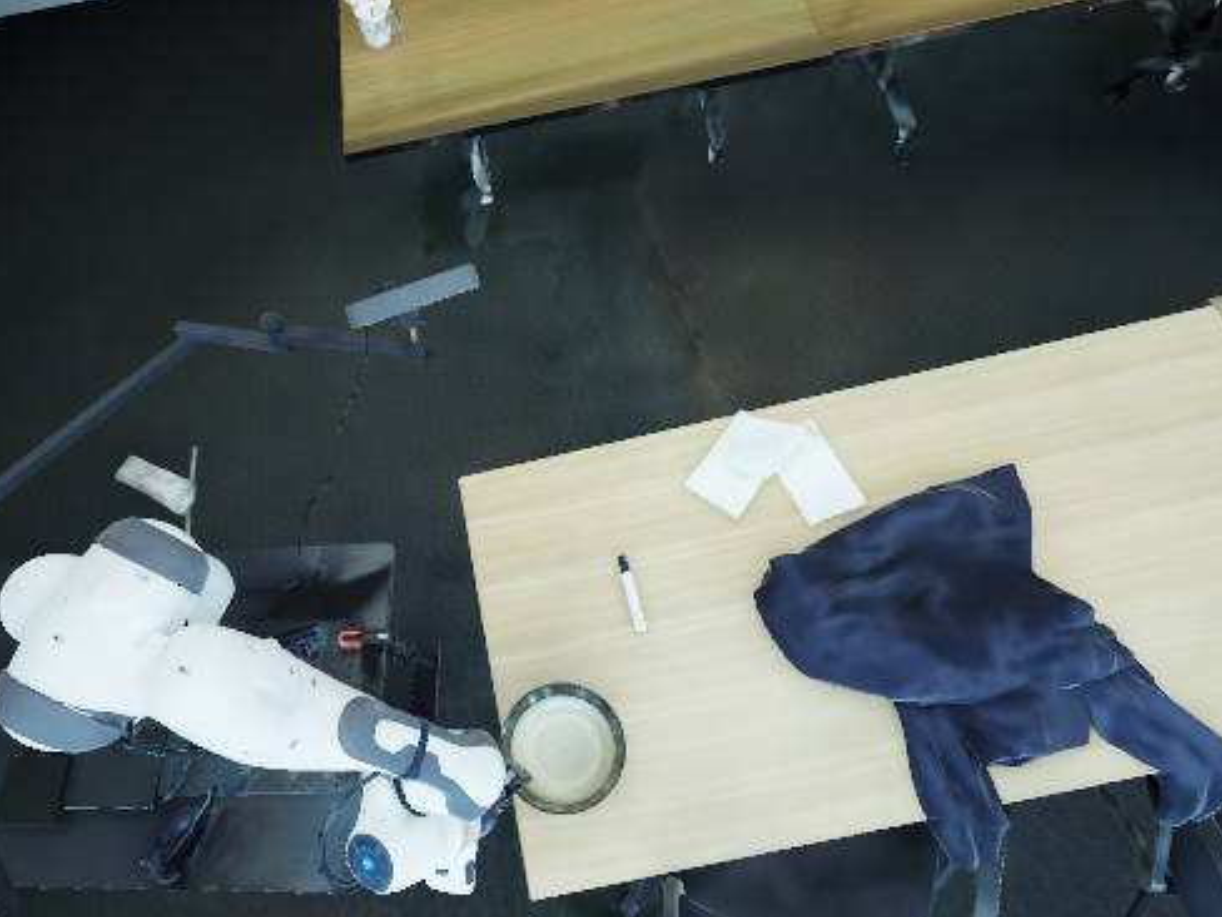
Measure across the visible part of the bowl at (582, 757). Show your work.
Physical span ≈ 20.1 cm
Opposite edges: (539, 686), (589, 808)
Span in pixels = sqrt((589 - 539)^2 + (808 - 686)^2) = 132 px
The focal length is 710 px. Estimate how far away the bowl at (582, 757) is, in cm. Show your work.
Distance from the camera = focal length * physical span / span in pixels = 710 * 20.1 / 132 = 108.1 cm
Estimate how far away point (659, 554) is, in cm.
130.2
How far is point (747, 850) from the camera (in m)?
1.073
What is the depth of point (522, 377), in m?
2.437
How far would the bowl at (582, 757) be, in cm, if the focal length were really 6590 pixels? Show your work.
Distance from the camera = focal length * physical span / span in pixels = 6590 * 20.1 / 132 = 1003.5 cm
